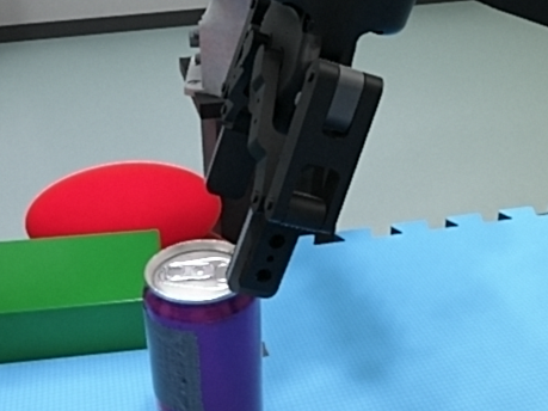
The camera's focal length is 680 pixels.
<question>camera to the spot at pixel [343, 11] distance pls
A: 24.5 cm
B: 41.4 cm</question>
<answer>A: 24.5 cm</answer>
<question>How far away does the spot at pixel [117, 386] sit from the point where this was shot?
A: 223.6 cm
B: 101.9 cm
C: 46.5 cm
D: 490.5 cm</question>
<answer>C: 46.5 cm</answer>
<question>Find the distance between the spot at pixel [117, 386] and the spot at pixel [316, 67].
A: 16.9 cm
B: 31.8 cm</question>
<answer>B: 31.8 cm</answer>
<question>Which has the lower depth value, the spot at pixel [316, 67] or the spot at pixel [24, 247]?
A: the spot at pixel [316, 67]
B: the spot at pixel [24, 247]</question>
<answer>A: the spot at pixel [316, 67]</answer>
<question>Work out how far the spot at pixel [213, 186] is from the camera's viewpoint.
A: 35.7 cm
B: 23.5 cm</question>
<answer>A: 35.7 cm</answer>
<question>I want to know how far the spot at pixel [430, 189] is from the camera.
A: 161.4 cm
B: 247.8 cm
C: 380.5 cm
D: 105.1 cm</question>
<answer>A: 161.4 cm</answer>
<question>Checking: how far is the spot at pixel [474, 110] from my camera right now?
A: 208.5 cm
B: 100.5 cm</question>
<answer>A: 208.5 cm</answer>
